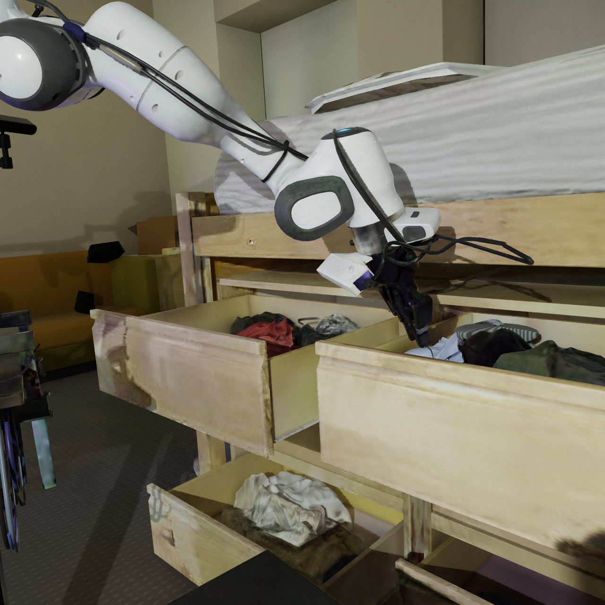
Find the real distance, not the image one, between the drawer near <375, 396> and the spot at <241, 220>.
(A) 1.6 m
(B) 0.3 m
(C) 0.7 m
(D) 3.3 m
(C) 0.7 m
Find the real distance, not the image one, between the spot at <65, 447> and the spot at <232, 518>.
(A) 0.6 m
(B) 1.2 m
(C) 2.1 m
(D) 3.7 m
(B) 1.2 m
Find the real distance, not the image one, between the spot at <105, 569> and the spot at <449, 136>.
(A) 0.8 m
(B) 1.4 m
(B) 1.4 m
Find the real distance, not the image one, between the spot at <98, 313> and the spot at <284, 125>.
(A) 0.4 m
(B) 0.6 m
(B) 0.6 m
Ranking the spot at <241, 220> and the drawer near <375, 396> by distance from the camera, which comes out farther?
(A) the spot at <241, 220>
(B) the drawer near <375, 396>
(A) the spot at <241, 220>
